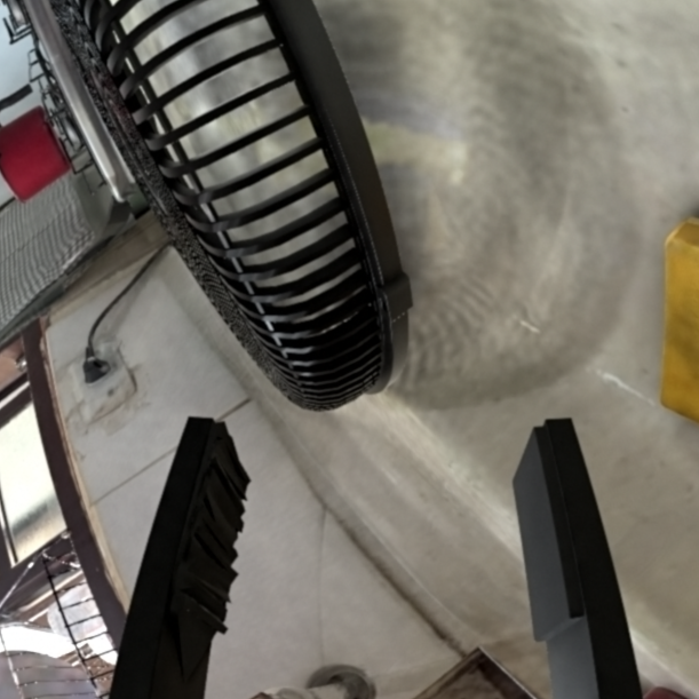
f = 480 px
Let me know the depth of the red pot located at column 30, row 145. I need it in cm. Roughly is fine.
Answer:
It's roughly 57 centimetres from the lens.
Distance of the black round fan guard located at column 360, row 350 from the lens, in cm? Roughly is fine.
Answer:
Approximately 22 centimetres.
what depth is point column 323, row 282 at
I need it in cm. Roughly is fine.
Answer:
About 17 centimetres from the camera.
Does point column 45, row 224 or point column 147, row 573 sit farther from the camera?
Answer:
My answer is point column 45, row 224.
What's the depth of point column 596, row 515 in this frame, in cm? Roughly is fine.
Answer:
About 9 centimetres.
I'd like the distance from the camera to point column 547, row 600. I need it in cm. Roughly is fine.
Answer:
Around 9 centimetres.
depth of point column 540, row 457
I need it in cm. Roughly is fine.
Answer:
It's 10 centimetres away.
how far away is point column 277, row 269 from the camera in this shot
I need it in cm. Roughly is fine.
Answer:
It's 16 centimetres away.
